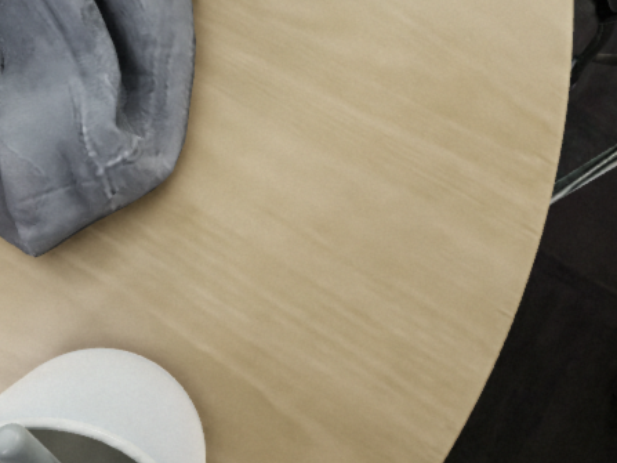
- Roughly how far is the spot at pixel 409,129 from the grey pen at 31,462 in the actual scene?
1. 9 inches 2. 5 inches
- 1.
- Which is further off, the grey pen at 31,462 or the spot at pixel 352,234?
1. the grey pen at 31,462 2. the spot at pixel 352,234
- 2.
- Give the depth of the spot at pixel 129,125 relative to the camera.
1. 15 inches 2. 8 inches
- 2.
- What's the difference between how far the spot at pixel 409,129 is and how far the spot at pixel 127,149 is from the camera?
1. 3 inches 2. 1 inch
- 1.
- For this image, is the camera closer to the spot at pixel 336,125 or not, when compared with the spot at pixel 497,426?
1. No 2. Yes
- 2.
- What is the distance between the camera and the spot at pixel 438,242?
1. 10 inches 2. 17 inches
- 1.
